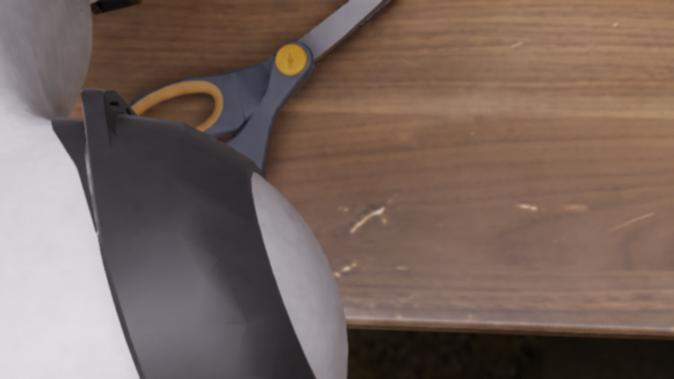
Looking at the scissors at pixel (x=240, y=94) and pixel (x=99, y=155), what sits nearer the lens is pixel (x=99, y=155).
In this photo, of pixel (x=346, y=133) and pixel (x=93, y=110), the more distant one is pixel (x=346, y=133).
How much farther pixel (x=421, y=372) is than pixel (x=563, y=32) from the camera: 3 ft.
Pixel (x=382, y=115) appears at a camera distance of 4 ft.
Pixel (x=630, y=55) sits 4 ft from the camera.
